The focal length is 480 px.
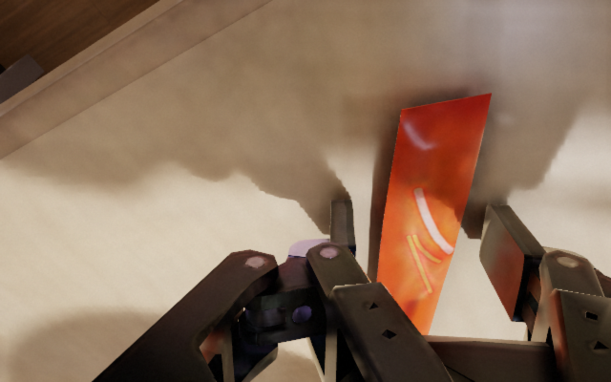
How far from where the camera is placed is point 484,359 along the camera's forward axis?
89mm

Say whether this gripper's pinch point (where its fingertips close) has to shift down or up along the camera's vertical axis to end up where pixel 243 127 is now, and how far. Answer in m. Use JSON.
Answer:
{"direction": "up", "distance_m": 0.032}

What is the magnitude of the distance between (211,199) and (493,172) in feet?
0.309

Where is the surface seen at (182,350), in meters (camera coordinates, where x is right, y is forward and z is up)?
(-0.022, 0.086, -0.029)

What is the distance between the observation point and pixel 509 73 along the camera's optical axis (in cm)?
13.0

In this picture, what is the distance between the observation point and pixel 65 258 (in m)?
0.192

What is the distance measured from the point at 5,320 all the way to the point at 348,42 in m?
0.206

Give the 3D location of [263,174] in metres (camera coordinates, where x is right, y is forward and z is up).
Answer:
(-0.014, 0.158, 0.006)

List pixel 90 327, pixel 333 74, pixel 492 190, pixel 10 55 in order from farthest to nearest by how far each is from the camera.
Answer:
pixel 10 55
pixel 90 327
pixel 492 190
pixel 333 74

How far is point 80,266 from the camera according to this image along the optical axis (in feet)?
0.639

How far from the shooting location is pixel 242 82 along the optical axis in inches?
5.40

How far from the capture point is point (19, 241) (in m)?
0.187

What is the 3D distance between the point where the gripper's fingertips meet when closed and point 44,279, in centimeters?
15.5

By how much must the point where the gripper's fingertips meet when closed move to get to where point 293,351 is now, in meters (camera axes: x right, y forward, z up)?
(-0.044, 0.057, -0.063)

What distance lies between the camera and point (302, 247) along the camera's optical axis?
13.4 centimetres

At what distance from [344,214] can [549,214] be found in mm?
71

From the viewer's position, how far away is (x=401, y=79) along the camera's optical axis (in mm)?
133

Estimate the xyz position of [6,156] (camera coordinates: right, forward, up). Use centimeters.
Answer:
(-10.1, 16.0, 1.2)

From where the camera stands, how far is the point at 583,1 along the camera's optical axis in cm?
11.7

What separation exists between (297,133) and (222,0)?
0.044 m

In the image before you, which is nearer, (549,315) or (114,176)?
(549,315)

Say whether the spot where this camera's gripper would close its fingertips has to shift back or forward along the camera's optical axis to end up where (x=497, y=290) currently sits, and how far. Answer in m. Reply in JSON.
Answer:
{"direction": "back", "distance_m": 0.022}

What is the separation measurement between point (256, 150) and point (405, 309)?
0.085m

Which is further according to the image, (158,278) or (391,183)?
(158,278)

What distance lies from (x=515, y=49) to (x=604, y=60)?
0.079ft

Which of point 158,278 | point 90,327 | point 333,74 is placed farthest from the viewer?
point 90,327
